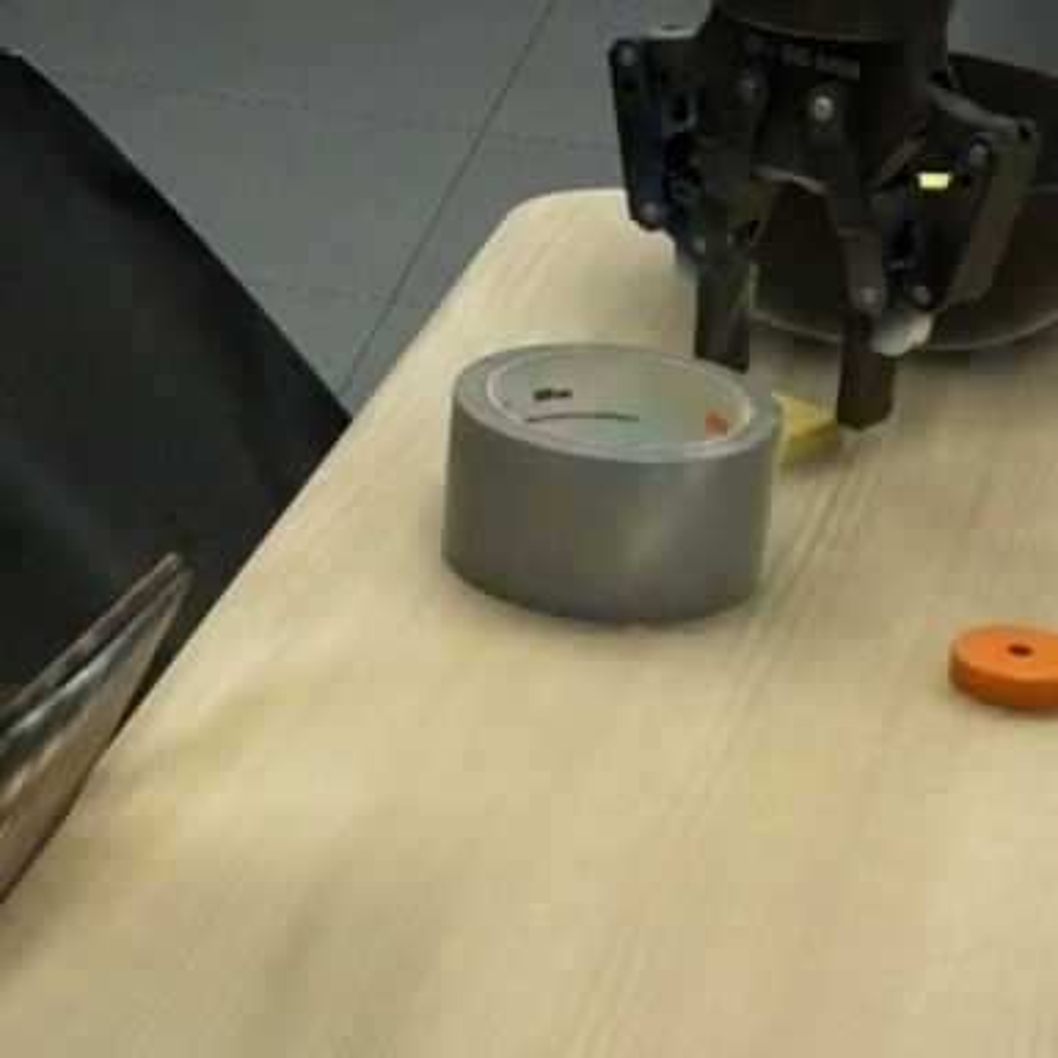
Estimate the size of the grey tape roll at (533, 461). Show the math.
Actual size ≈ 9.1 cm
Edge pixels: (446, 468), (773, 498)
Size in the image = sqrt((773 - 446)^2 + (498 - 468)^2) = 328 px
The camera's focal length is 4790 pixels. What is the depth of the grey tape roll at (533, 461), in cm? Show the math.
Depth = focal length * actual size / size in the image = 4790 * 9.1 / 328 = 132.9 cm
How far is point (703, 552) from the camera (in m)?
1.309
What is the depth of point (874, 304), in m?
1.411
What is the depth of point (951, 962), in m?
1.135
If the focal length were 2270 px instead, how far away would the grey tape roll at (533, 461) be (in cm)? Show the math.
Depth = focal length * actual size / size in the image = 2270 * 9.1 / 328 = 63.0 cm
